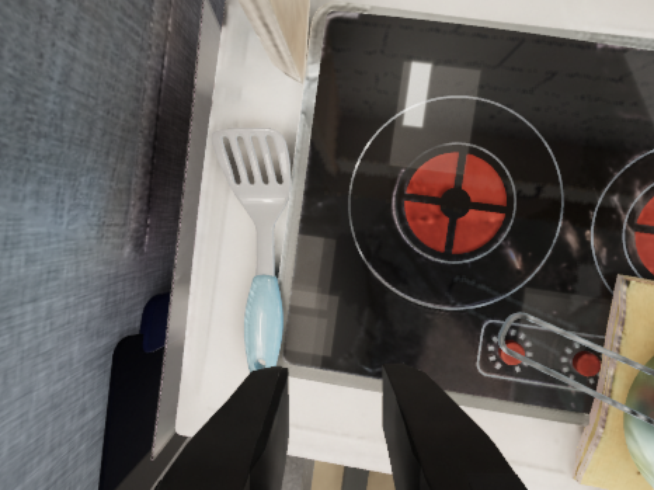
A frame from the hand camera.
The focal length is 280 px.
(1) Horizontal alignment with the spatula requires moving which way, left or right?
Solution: left
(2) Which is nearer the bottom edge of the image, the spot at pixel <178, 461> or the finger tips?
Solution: the spot at pixel <178, 461>
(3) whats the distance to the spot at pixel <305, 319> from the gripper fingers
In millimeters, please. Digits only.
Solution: 65
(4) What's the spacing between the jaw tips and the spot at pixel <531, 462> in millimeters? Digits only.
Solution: 140
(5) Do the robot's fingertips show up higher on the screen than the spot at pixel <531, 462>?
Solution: yes
